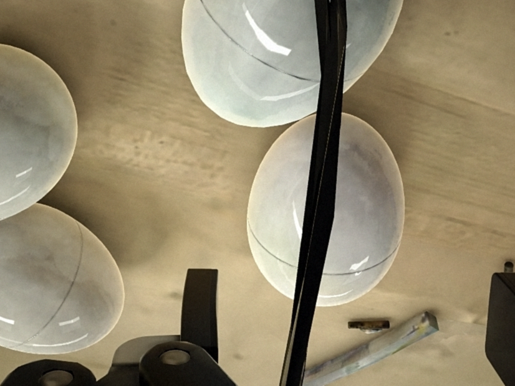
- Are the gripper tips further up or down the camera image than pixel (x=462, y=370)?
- up
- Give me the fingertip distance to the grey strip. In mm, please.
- 132 millimetres
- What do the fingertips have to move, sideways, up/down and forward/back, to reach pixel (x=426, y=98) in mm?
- right by 29 millimetres, then up by 39 millimetres, then forward by 50 millimetres
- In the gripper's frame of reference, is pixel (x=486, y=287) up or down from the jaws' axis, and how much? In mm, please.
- down by 42 millimetres
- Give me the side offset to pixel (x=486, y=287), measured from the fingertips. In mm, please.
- right by 70 millimetres
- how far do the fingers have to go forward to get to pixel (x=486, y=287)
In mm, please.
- 96 millimetres
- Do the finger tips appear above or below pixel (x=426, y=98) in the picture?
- below
